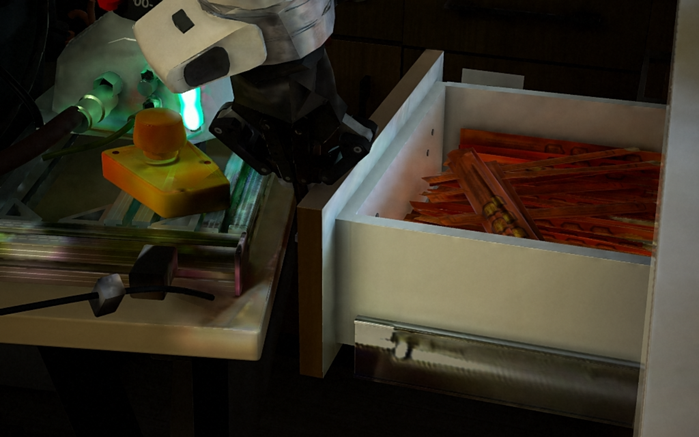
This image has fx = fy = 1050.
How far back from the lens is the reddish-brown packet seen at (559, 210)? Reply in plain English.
It's about 94.9 cm away.

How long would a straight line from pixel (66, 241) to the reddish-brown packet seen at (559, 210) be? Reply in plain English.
It comes to 43.3 cm.

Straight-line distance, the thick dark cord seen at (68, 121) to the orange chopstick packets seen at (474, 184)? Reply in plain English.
36.7 cm or so.

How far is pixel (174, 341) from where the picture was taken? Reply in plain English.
Somewhere near 79.1 cm.

